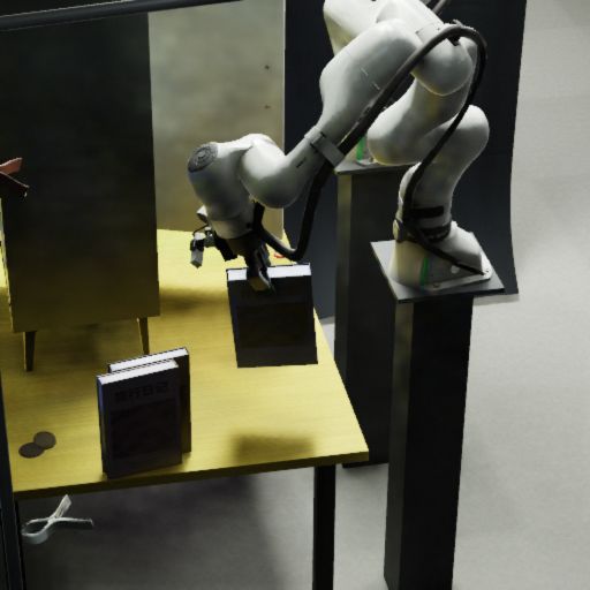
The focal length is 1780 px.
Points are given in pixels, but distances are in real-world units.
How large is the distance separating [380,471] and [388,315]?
48.3 cm

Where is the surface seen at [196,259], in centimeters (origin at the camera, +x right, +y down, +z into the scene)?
(-19.0, -6.8, 343.5)

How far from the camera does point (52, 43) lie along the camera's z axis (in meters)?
3.465

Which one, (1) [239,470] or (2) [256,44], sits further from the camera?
(2) [256,44]

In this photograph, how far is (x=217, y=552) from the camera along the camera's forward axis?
4523 millimetres

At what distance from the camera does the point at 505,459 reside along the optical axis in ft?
15.931

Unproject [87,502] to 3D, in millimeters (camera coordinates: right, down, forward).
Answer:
(-548, 548, 4688)

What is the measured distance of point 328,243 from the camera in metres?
5.429

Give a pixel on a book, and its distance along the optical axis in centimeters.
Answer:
(259,337), 359.7 centimeters

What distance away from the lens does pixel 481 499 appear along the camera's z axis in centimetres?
470.8

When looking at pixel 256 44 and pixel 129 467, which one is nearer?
pixel 129 467

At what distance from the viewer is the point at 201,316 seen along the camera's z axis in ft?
13.348

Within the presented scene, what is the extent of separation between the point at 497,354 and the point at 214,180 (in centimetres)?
216.2

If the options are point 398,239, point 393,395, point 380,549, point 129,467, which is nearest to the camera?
point 129,467

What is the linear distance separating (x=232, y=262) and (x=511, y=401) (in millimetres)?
1182

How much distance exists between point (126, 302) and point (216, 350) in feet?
0.835

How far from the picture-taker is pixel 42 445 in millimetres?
3649

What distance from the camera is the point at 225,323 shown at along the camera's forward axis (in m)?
4.045
